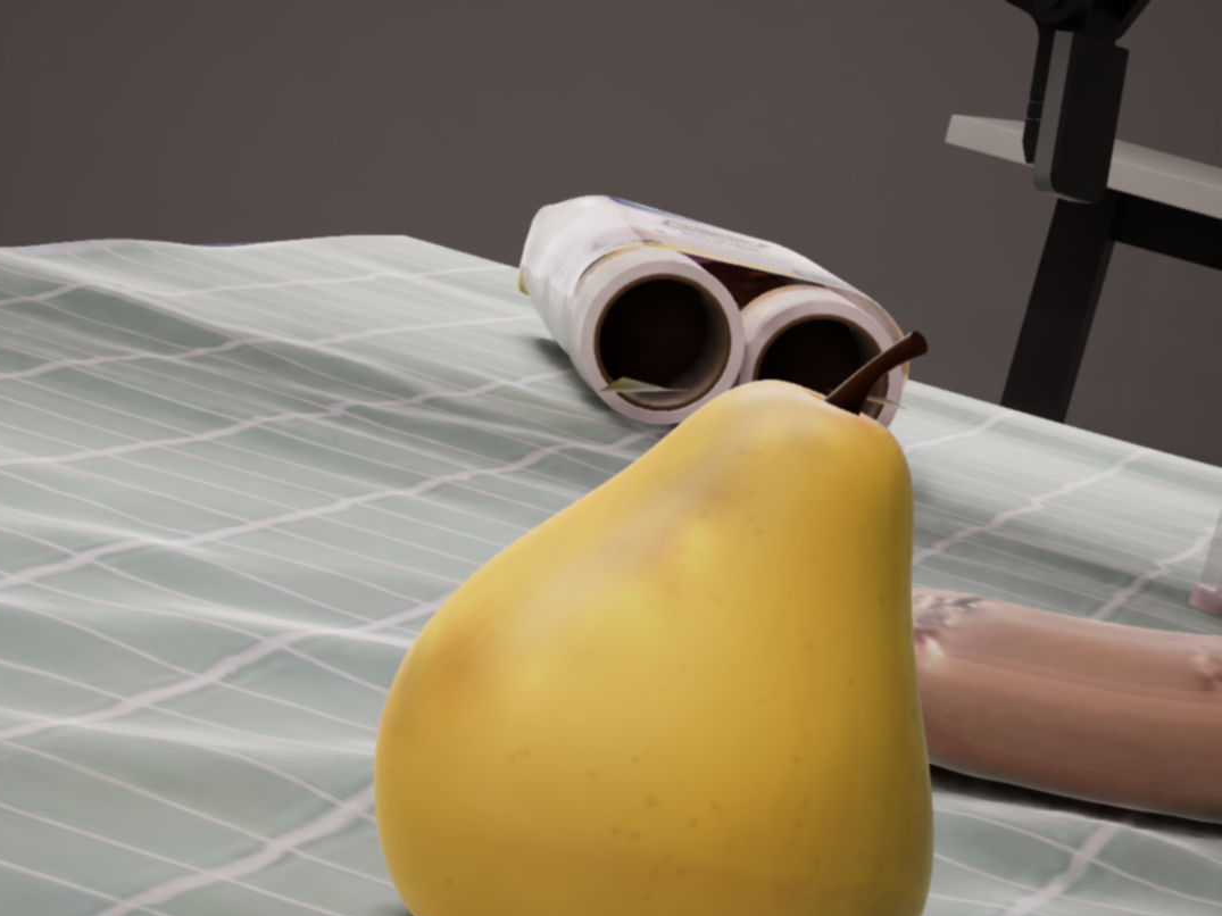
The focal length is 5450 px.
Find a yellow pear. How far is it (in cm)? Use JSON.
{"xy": [680, 712], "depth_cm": 73.0}
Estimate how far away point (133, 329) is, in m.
1.420
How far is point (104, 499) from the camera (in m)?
1.099
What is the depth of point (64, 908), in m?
0.706
